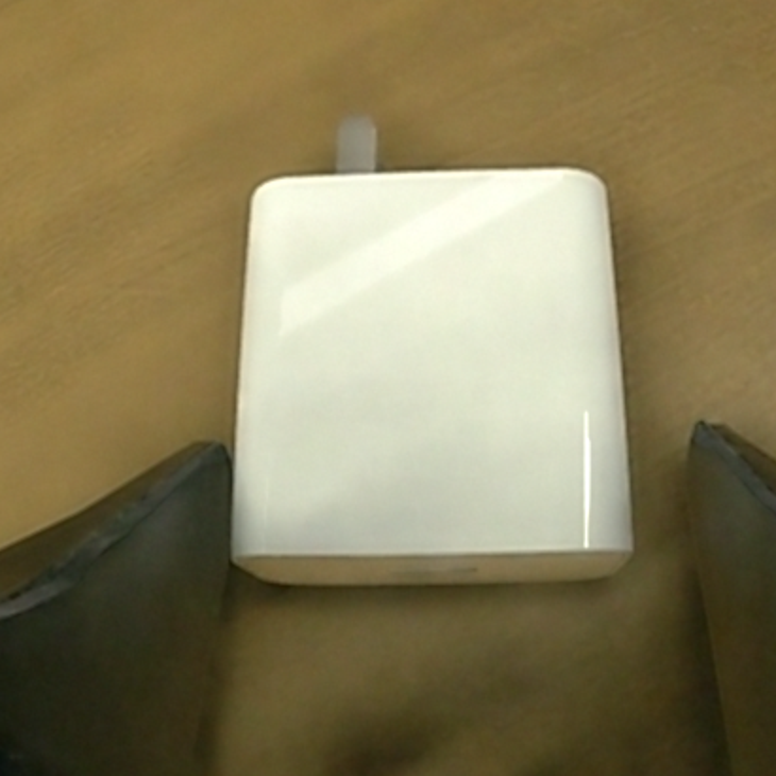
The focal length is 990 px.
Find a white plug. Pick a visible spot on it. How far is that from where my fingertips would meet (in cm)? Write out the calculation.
Where the fingertips would meet: pixel (450, 422), depth ≈ 14.5 cm
White plug: pixel (452, 414), depth ≈ 13.1 cm
Ahead = object depth − fingertip depth = 13.1 − 14.5 = -1.4 cm
Right of the fingertips ≈ 0.0 cm
Down from the fingertips ≈ -0.2 cm
Straight-line distance = √(ahead² + right² + down²) = √((-1.4)² + 0.0² + (-0.2)²) = 1.4 cm
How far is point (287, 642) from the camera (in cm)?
15.2
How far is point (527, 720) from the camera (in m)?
0.15
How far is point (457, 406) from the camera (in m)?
0.13
